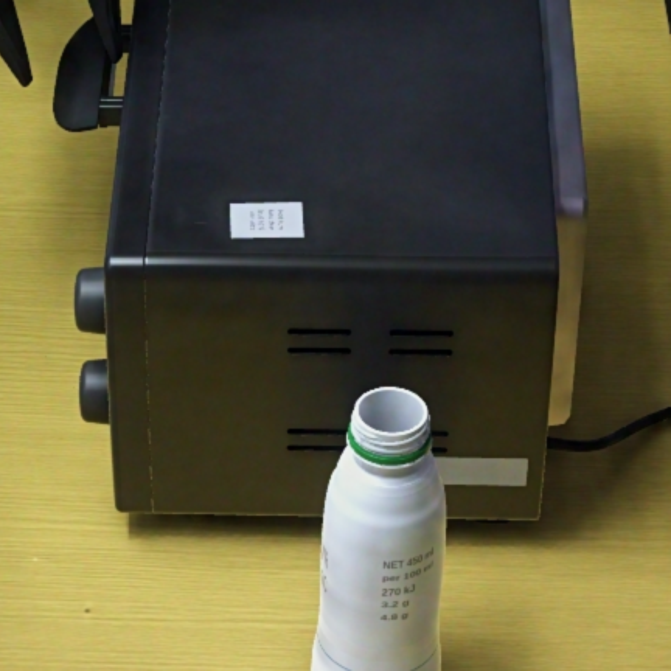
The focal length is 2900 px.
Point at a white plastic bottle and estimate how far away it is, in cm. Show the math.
Pixel: (378, 516)
Endpoints: (323, 527), (445, 532)
Apparent span = √((445 − 323)² + (532 − 527)²) = 122 px
Physical span ≈ 5.9 cm
Depth = focal length × physical span ÷ apparent span = 2900 × 5.9 ÷ 122 = 140.2 cm
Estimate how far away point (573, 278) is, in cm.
153.8
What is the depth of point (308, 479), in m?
1.55
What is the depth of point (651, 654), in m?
1.52
